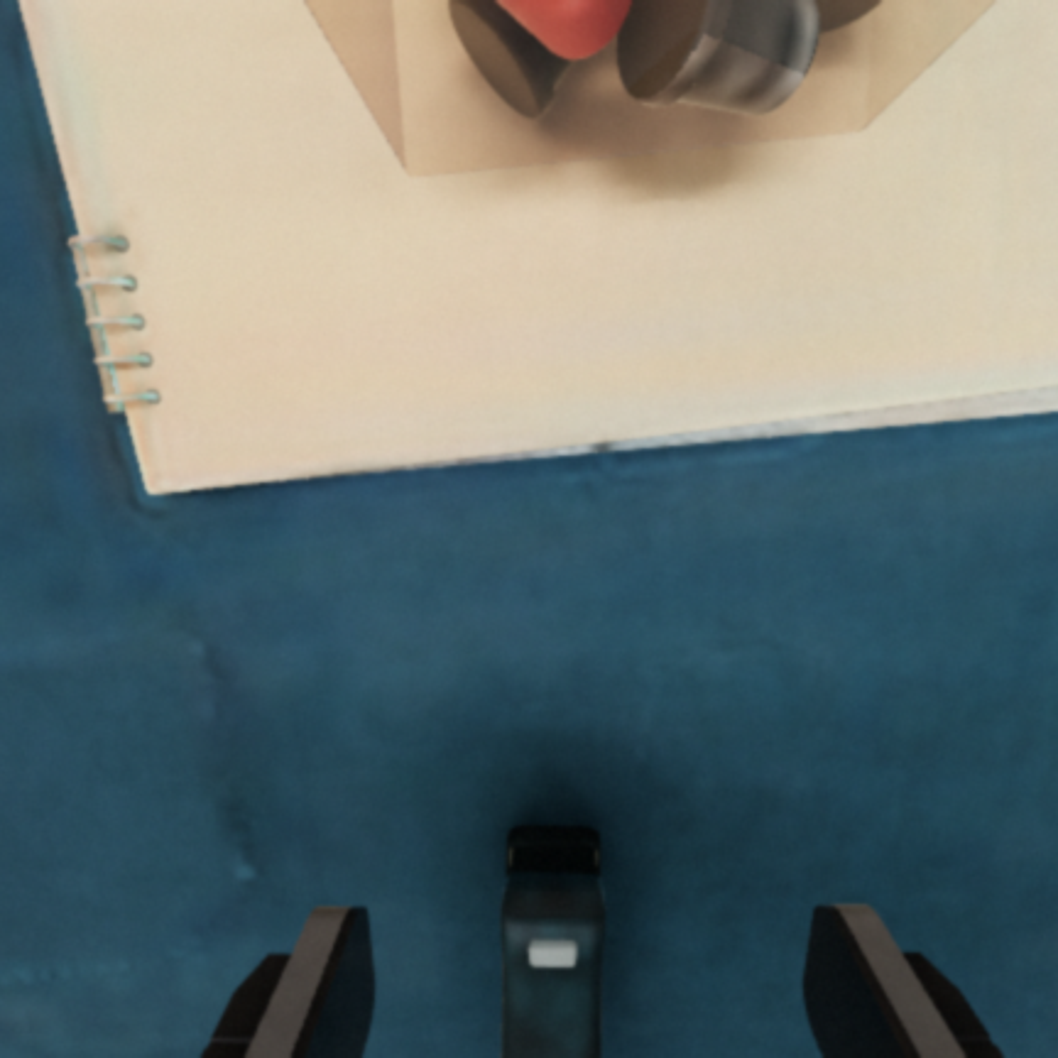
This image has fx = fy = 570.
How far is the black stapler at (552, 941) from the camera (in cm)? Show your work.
Physical span ≈ 2.6 cm
Opposite edges: (502, 941), (604, 941)
Apparent span = 604 − 502 = 102 px
Depth = focal length × physical span ÷ apparent span = 570 × 2.6 ÷ 102 = 14.5 cm
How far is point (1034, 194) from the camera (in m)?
0.14
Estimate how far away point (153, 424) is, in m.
0.15
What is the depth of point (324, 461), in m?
0.16
